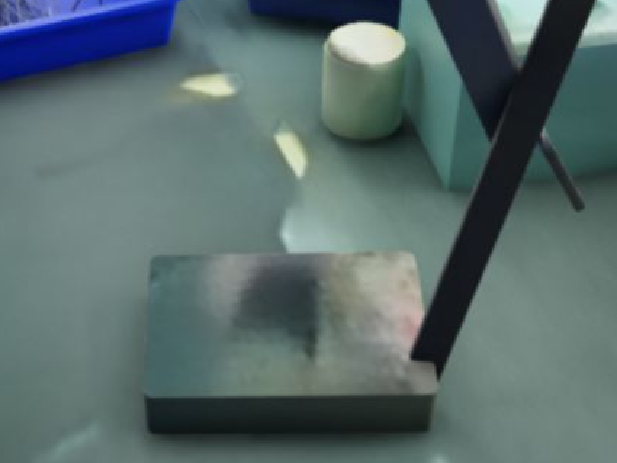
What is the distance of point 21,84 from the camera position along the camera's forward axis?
936 millimetres

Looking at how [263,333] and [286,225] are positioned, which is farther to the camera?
[286,225]

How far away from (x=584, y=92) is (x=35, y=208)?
1.170 feet

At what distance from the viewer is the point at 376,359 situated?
696 mm

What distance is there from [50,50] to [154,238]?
205mm

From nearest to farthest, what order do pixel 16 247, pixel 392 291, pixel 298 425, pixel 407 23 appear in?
pixel 298 425
pixel 392 291
pixel 16 247
pixel 407 23

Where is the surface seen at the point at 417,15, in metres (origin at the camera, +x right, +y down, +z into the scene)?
(0.072, -0.145, 0.872)

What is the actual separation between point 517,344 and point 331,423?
128 millimetres

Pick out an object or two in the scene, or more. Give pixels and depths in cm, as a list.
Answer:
- pale green round can (354,67): 85.5 cm

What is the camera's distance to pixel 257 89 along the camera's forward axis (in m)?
0.939

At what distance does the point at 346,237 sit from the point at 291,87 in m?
0.168

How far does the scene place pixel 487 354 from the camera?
746mm

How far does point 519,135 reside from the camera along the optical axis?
24.48 inches

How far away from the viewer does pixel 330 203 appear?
843 millimetres

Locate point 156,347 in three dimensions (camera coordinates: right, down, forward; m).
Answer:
(-0.083, 0.063, 0.697)

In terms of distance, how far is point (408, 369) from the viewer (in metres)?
0.692

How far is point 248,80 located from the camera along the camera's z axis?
94.7cm

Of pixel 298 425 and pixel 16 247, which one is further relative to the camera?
pixel 16 247
